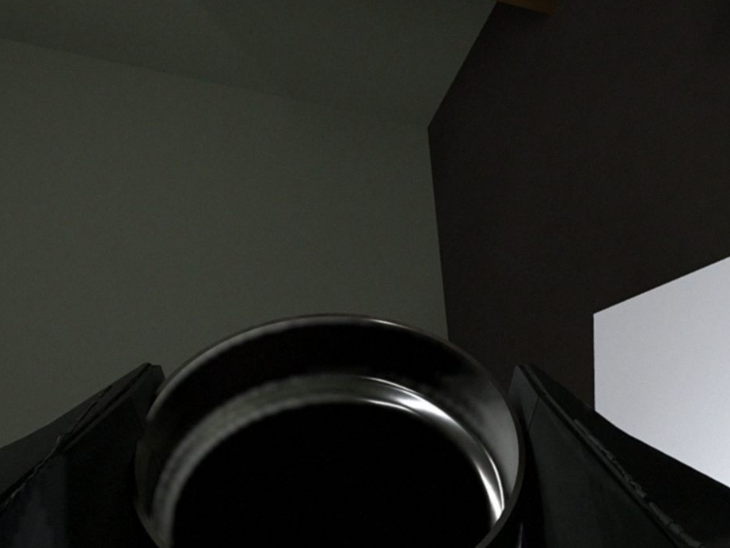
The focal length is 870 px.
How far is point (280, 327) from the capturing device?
15.4cm

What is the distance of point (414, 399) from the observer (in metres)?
0.16

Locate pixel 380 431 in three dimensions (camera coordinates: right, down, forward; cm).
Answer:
(0.3, 3.3, 18.2)

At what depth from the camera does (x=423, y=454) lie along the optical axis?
18.6 centimetres

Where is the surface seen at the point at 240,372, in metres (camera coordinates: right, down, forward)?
(-0.022, 0.018, 0.155)

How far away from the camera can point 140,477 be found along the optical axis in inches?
5.10

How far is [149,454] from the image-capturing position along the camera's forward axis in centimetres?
13.7

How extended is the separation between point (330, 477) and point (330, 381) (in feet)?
0.14

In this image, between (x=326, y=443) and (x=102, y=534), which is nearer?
(x=102, y=534)

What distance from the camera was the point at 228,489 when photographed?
7.36 inches

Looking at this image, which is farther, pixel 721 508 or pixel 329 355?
pixel 329 355

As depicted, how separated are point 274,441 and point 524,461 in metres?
0.07

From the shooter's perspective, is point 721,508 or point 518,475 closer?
point 721,508

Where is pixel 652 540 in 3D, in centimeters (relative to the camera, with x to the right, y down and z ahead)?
(2.7, 2.5, 8.2)

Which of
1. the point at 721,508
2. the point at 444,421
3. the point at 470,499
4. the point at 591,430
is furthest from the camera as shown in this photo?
the point at 470,499

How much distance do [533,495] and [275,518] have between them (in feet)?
0.28

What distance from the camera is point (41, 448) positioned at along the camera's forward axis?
10.2 cm

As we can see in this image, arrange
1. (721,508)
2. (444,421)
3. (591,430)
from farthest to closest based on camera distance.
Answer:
(444,421) > (591,430) > (721,508)

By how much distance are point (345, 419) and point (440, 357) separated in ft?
0.11

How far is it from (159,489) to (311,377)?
0.04m

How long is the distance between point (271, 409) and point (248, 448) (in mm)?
25

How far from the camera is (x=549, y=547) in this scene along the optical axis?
122mm

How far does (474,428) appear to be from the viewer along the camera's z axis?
0.15 metres
